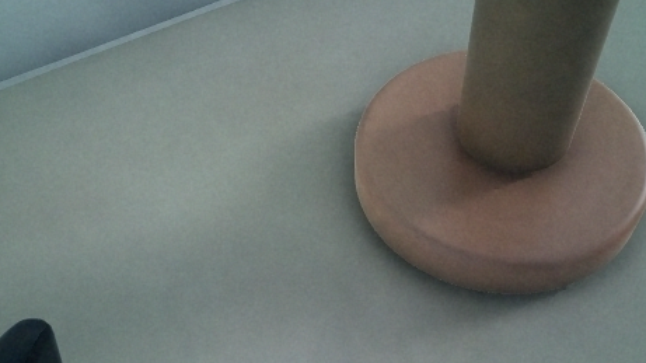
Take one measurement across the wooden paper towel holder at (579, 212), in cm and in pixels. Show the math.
Physical size ≈ 12.2 cm
Edges: (354, 143), (644, 209)
Apparent size = sqrt((644 - 354)^2 + (209 - 143)^2) = 297 px
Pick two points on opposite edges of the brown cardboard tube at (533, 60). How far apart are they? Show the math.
Physical size ≈ 4.7 cm
Edges: (466, 51), (595, 70)
Apparent size = sqrt((595 - 466)^2 + (70 - 51)^2) = 130 px
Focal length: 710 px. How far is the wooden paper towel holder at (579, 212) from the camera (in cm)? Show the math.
Distance from the camera = focal length * physical size / apparent size = 710 * 12.2 / 297 = 29.2 cm
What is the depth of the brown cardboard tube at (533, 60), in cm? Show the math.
Distance from the camera = focal length * physical size / apparent size = 710 * 4.7 / 130 = 25.7 cm
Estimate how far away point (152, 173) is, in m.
0.340
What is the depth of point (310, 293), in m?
0.296
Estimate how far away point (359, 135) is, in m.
0.319
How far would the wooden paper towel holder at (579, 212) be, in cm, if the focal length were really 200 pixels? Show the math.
Distance from the camera = focal length * physical size / apparent size = 200 * 12.2 / 297 = 8.2 cm
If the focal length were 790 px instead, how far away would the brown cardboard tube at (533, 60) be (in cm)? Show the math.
Distance from the camera = focal length * physical size / apparent size = 790 * 4.7 / 130 = 28.6 cm
